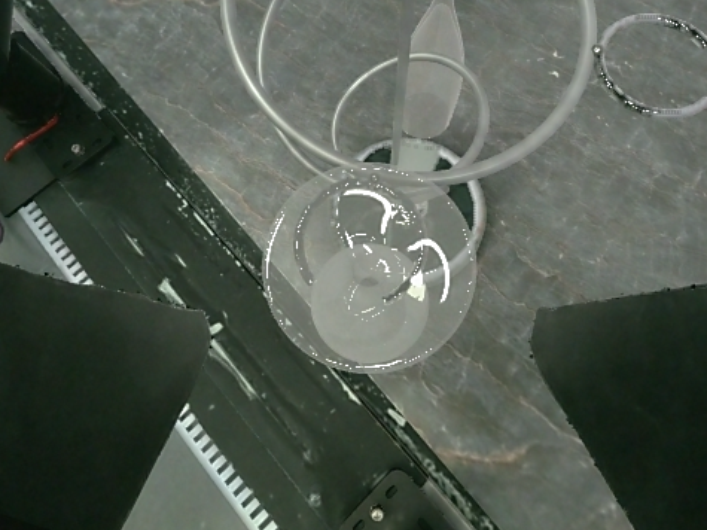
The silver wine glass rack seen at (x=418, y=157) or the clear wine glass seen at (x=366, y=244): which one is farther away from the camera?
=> silver wine glass rack
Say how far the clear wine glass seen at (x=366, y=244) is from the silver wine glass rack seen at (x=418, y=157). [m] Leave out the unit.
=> 0.262
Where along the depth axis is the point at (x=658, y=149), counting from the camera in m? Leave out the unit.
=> 0.388
